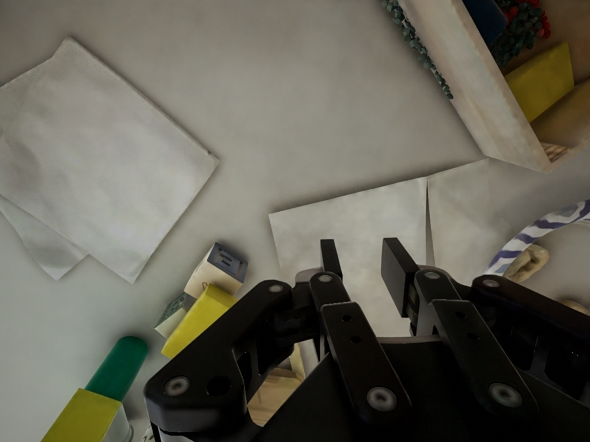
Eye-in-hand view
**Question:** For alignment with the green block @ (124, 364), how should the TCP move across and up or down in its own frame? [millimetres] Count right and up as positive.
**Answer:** (-163, -115)

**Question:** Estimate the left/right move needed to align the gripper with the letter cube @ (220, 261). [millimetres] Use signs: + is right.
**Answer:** -85

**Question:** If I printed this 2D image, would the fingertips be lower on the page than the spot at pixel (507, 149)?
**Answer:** yes

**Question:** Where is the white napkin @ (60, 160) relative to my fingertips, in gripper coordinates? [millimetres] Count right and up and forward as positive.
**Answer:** (-193, 37, 73)

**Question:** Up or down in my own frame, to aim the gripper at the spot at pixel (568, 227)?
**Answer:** down

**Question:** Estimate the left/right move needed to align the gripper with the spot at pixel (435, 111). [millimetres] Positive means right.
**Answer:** 63

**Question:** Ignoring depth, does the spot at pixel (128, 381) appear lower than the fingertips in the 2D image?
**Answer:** yes

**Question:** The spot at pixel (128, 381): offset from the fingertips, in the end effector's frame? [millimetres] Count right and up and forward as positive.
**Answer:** (-157, -124, 41)

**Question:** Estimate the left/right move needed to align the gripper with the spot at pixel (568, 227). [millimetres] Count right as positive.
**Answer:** 176

